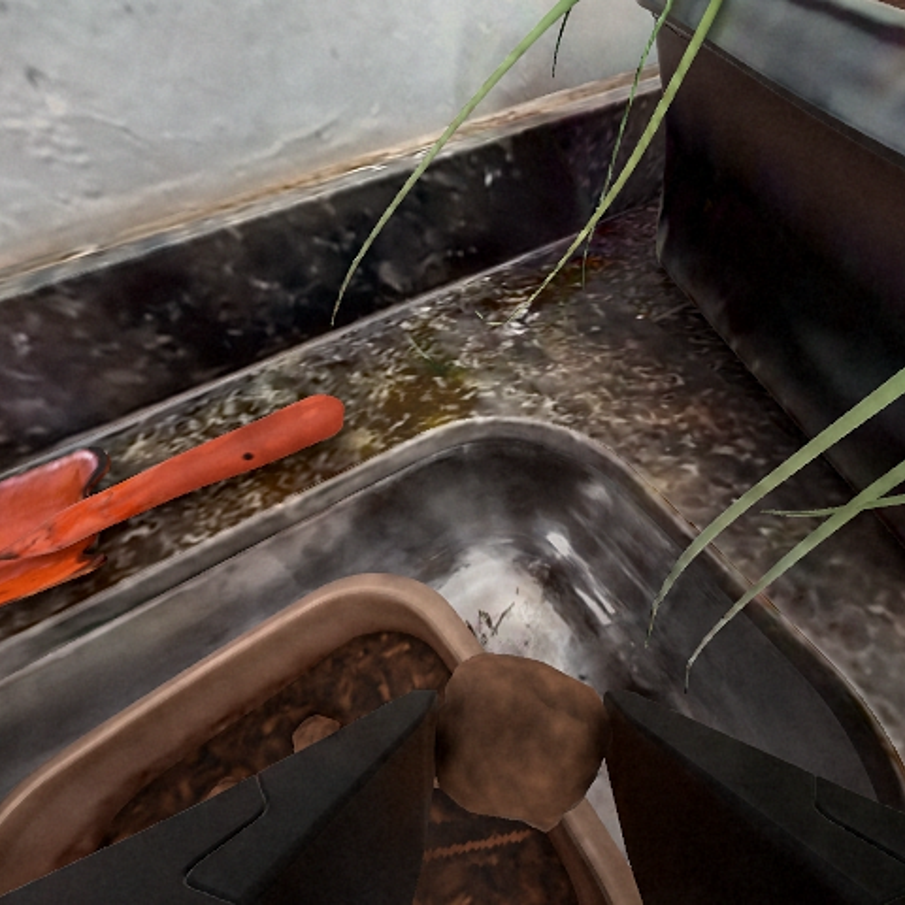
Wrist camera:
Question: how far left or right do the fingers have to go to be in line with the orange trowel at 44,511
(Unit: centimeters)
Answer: 23.9 cm to the left

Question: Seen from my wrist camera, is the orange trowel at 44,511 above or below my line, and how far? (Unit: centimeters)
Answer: 2.2 cm up

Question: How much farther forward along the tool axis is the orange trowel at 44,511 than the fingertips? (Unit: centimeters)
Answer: 17.3 cm

